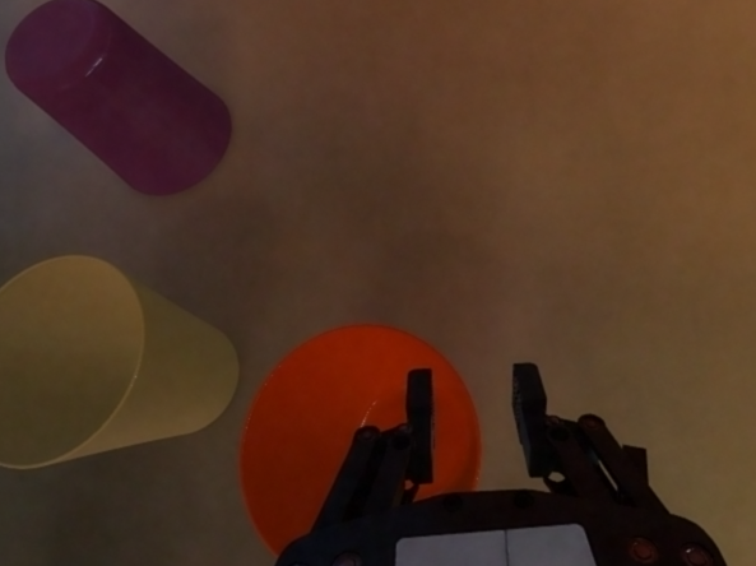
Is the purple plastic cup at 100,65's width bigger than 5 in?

no

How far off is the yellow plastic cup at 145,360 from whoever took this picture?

Maybe 7.0 in.

